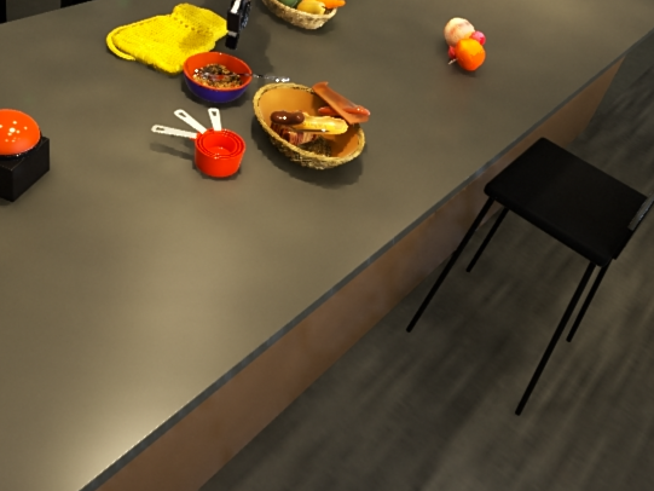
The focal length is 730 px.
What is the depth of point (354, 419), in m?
2.02
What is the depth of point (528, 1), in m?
2.35
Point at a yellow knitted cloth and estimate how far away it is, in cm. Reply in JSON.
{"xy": [203, 29], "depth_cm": 169.0}
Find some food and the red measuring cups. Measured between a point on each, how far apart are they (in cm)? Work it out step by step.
Food: pixel (293, 123), depth ~ 141.1 cm
Red measuring cups: pixel (214, 148), depth ~ 136.7 cm
Offset in the image plane ~ 15.2 cm
Depth offset = 141.1 - 136.7 = 4.4 cm
Total distance = sqrt(offset in the image plane**2 + depth offset**2) = sqrt(15.2**2 + 4.4**2) = 15.8 cm
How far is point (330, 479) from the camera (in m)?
1.87
